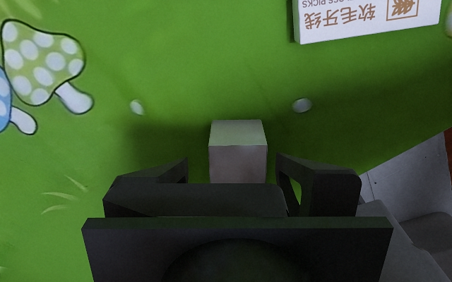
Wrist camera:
Q1. I want to know how far the point at <407, 5> is from the camera.
A1. About 180 mm from the camera.

Q2. I want to know how far the point at <407, 9> is from the camera.
A2. About 180 mm from the camera.

Q3. I want to know how far the point at <320, 16> is from the camera.
A3. About 182 mm from the camera.

Q4. Is the gripper currently to the right of the point at <407, 5>, so that it must move left?
A4. no

Q5. Need to align with the point at <320, 16>: what's my horizontal and vertical correction?
A5. Jog 50 mm right and 90 mm up.

Q6. In which direction and by how much should the end effector translate sideways to align with the point at <407, 9>?
A6. Roughly 98 mm right.

